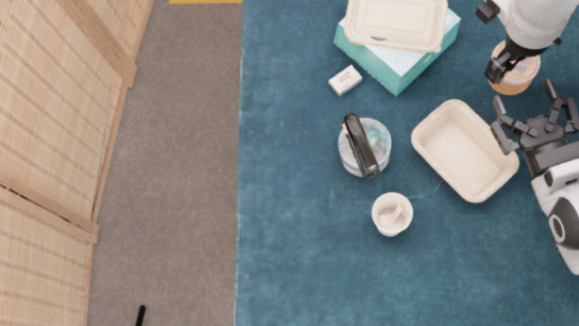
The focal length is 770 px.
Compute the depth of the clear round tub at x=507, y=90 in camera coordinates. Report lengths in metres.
Seen from the camera, the clear round tub at x=507, y=90 lies at a depth of 1.4 m.
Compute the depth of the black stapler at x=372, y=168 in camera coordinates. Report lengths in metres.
Seen from the camera, the black stapler at x=372, y=168 lies at a depth of 1.4 m.
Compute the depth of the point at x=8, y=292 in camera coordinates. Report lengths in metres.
Seen from the camera, the point at x=8, y=292 lies at a depth of 1.7 m.
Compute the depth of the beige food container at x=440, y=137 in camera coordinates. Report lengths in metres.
Seen from the camera, the beige food container at x=440, y=137 lies at a depth of 1.5 m.
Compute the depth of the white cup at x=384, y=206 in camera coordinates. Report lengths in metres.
Seen from the camera, the white cup at x=384, y=206 lies at a depth of 1.4 m.
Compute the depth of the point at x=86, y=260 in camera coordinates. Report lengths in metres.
Seen from the camera, the point at x=86, y=260 lies at a depth of 2.2 m.
